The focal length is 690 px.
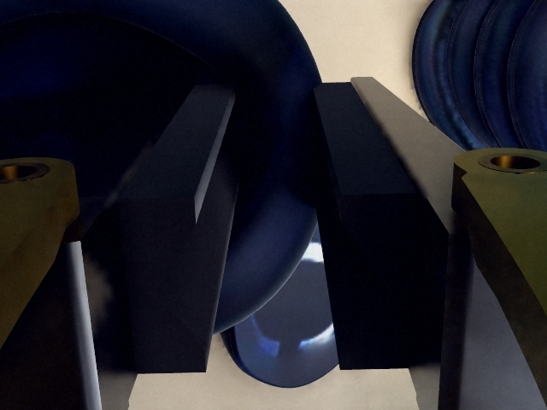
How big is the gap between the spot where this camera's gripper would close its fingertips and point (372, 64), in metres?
0.20

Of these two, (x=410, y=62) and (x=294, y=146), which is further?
(x=410, y=62)

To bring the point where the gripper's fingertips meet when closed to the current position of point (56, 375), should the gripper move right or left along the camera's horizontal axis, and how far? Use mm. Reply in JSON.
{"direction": "left", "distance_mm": 18}

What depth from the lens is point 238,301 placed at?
11.9 cm

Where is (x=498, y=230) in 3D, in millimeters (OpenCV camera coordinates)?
(14, 2, 43)

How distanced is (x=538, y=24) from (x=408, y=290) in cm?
22.5

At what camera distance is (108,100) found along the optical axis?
0.448 feet

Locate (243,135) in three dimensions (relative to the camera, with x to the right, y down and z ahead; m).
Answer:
(-0.006, -0.014, 0.140)

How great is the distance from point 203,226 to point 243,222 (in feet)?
0.07

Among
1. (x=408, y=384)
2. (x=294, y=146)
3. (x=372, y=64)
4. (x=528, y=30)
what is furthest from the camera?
(x=408, y=384)

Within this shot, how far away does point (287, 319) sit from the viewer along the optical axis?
32.5 centimetres

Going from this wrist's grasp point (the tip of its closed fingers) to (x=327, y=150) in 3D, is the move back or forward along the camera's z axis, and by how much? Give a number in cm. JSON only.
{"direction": "back", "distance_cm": 4.6}

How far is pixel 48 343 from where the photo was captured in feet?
0.19

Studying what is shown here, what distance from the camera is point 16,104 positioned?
5.31 inches

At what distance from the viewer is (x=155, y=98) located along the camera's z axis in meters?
0.11

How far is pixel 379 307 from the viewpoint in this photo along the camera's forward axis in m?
0.07

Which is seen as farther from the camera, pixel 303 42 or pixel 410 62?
pixel 410 62

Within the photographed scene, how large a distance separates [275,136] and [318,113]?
0.60 inches

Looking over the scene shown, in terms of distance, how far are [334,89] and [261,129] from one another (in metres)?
0.01

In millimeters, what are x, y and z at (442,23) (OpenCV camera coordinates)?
(77, -83, 313)

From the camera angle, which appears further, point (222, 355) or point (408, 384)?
point (408, 384)

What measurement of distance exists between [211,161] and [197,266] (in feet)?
0.04

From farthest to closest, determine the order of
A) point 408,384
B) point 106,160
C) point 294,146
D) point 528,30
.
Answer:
point 408,384, point 528,30, point 294,146, point 106,160

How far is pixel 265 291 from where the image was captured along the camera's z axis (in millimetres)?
122

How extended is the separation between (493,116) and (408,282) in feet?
0.80

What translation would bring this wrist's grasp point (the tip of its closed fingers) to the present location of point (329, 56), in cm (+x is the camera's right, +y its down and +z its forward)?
(2.5, -5.5, 18.1)

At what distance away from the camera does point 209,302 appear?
3.27 inches
